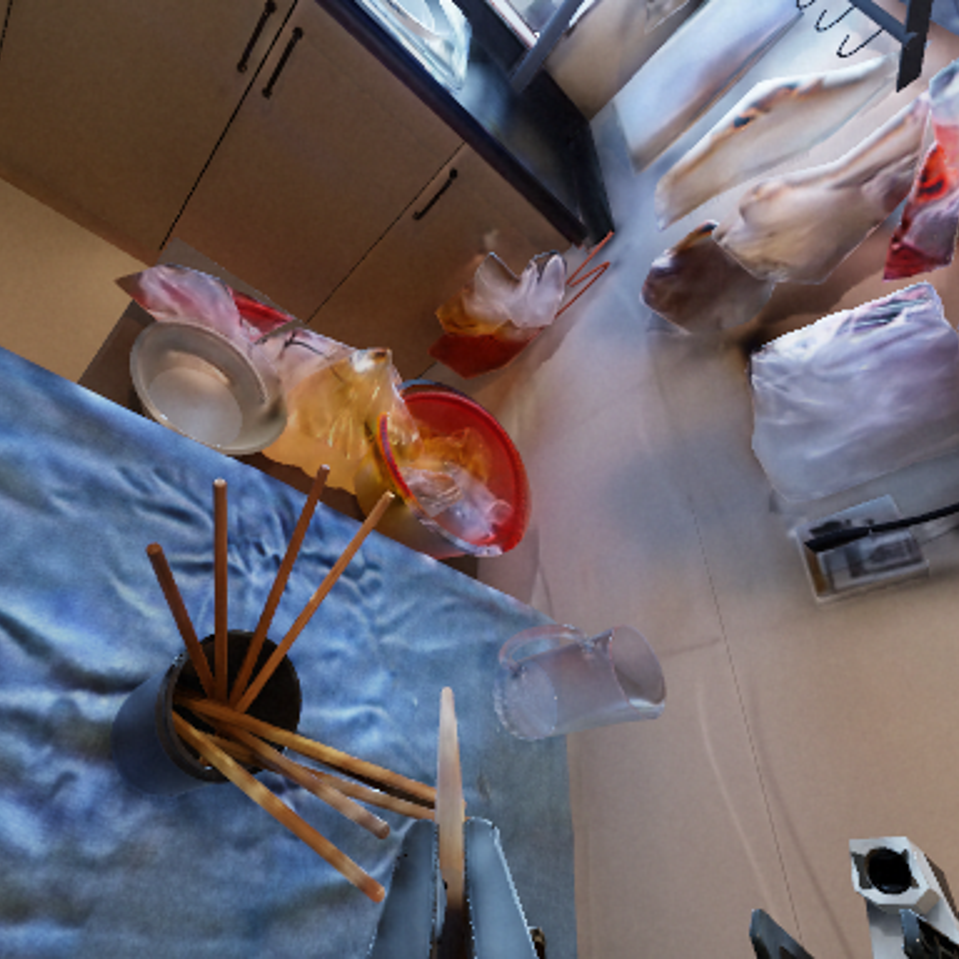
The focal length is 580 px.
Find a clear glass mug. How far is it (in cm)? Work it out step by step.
Position in the image: (620, 663)
Opposite edges: (492, 691), (658, 661)
Size in the image = √((658 − 492)² + (691 − 661)²) = 169 px
Physical size ≈ 16.9 cm
Depth = focal length × physical size ÷ size in the image = 580 × 16.9 ÷ 169 = 58.0 cm
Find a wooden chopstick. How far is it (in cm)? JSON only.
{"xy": [343, 760], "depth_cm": 30.2}
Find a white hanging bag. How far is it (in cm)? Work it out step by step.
Position in the image: (877, 413)
Opposite edges: (828, 317), (886, 471)
Size in the image = √((886 − 828)² + (471 − 317)²) = 165 px
Physical size ≈ 17.6 cm
Depth = focal length × physical size ÷ size in the image = 580 × 17.6 ÷ 165 = 61.9 cm
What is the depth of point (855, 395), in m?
0.58
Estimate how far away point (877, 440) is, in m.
0.60
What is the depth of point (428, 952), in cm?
7.2
